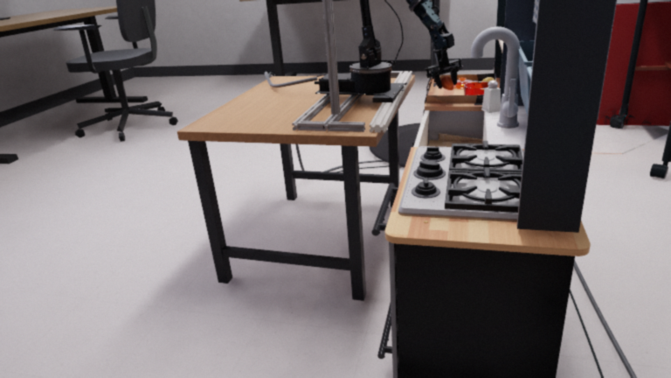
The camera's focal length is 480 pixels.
Comparing the spot at pixel [144, 298] with the tap spout @ [511, 65], the object at greater depth is the spot at pixel [144, 298].
The white shaker @ [492, 94] sits 1.23 meters from the camera.
In terms of distance to the camera, between the spot at pixel [281, 286] and the knob @ [437, 170] the larger belongs to the spot at pixel [281, 286].
Going straight from the white shaker @ [492, 94] to the tap spout @ [511, 65] covers 0.15 meters.
The depth of the spot at pixel [638, 187] is 1.96 meters.
Of the spot at pixel [266, 102] and the spot at pixel [521, 124], the more remote from the camera is the spot at pixel [266, 102].
The z-distance from the camera to the spot at pixel [441, 26] is 1.31 meters.
The spot at pixel [638, 187] lies at a distance from the knob @ [437, 170] of about 1.49 meters.
